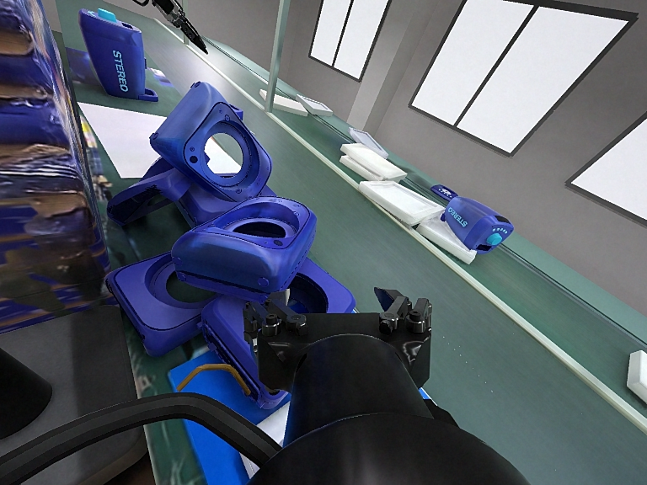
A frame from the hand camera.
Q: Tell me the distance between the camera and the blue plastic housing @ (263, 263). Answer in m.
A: 0.277
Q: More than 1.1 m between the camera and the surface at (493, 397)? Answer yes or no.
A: No.
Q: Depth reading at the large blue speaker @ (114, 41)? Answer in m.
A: 0.773
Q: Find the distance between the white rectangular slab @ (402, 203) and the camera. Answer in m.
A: 1.014
